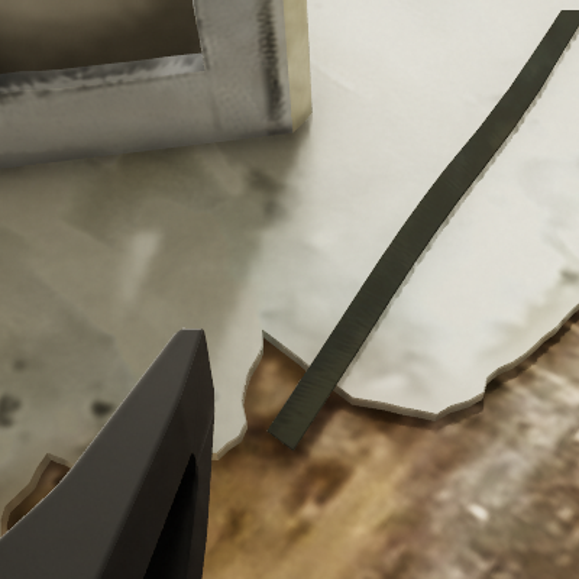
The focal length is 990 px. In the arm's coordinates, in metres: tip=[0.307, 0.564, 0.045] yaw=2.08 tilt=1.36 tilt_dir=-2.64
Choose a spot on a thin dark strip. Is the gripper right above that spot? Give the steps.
Thin dark strip: at (479, 149)
Where the gripper would land: (389, 567)
Offset right in the image ~ 0.024 m
Offset up in the image ~ 0.102 m
Image right, in the arm's axes = (cos(yaw), sin(yaw)) = (cos(2.08), sin(2.08)) = (-0.487, 0.873)
Image up, in the arm's axes = (-sin(yaw), cos(yaw)) = (-0.873, -0.487)
Move = offset right * image right + offset up * image up = 0.024 * (-0.487, 0.873) + 0.102 * (-0.873, -0.487) = (-0.101, -0.029) m
Goal = tip + move = (0.307, 0.564) + (-0.101, -0.029) = (0.206, 0.535) m
Length of the move = sqrt((-0.101)**2 + (-0.029)**2) = 0.105 m
Lined up (within 0.02 m)? 0.105 >= 0.02, so no
